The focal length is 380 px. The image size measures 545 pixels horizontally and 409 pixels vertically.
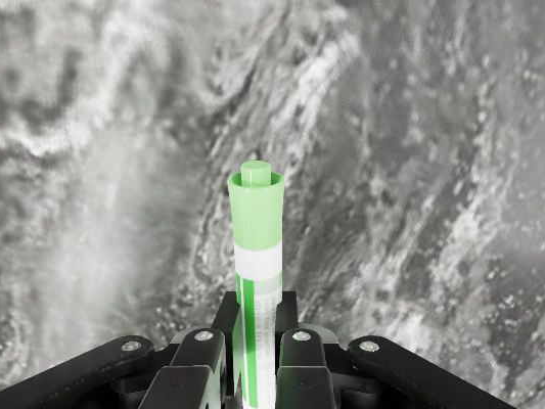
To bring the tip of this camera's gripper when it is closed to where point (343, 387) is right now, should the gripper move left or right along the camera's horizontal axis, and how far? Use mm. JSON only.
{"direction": "right", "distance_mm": 23}

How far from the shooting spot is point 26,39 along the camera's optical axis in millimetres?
182

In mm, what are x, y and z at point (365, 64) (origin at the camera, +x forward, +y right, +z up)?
(177, 43, 65)

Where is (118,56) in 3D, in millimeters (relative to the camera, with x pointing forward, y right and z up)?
(182, -72, 69)

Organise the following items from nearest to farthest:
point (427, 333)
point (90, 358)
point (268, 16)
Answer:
point (90, 358), point (268, 16), point (427, 333)

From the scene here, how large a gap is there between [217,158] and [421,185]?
0.102 m

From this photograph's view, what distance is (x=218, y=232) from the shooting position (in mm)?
198

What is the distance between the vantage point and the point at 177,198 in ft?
0.639

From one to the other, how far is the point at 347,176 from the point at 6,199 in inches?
6.80

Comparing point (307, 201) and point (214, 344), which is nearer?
point (214, 344)

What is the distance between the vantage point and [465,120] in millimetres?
180

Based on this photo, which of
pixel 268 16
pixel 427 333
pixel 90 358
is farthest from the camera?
pixel 427 333

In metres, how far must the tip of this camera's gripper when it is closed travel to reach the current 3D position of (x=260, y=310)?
0.021

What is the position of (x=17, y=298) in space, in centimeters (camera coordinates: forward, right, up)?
(21.0, -13.7, -5.0)

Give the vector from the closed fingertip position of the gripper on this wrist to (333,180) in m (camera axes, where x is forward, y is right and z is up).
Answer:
(0.033, 0.035, 0.057)

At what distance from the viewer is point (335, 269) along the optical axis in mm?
199

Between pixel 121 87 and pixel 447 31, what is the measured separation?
15.4 centimetres

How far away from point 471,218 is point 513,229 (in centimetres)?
2.2

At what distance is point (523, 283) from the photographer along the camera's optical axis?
0.196 m

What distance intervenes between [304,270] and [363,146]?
70 mm

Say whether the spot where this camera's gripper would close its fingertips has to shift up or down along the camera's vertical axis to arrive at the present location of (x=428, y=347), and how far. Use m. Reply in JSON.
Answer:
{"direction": "down", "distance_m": 0.032}

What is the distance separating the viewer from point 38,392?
86 mm

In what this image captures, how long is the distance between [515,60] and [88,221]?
22.2cm

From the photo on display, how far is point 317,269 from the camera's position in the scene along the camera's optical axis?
19.9 cm

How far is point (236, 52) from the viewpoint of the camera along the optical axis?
17.9cm

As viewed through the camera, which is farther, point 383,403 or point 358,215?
point 358,215

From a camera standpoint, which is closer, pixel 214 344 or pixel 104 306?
pixel 214 344
